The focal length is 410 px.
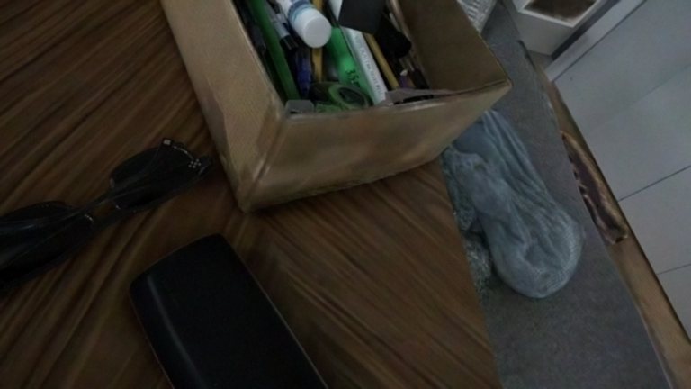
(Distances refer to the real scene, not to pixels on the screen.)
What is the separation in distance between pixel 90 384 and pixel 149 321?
4.4 cm

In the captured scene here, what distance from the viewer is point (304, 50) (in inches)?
12.49

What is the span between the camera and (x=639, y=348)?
40.55 inches

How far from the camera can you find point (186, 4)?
0.283 m

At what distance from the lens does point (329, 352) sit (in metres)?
0.266

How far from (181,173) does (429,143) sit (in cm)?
18.8

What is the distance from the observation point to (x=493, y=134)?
3.440ft

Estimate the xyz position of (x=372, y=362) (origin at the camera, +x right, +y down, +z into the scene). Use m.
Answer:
(0.018, 0.113, 0.274)

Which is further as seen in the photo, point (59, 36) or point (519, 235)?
point (519, 235)

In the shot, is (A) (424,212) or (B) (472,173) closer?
(A) (424,212)

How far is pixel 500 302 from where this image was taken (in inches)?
35.54

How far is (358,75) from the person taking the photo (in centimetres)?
32.8

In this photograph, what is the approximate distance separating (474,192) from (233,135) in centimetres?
79.7

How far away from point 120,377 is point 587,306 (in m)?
1.082

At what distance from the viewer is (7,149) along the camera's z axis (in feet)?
0.797

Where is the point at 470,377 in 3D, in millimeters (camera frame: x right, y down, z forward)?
(91, 134, 299)

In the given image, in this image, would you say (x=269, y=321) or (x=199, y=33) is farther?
(x=199, y=33)
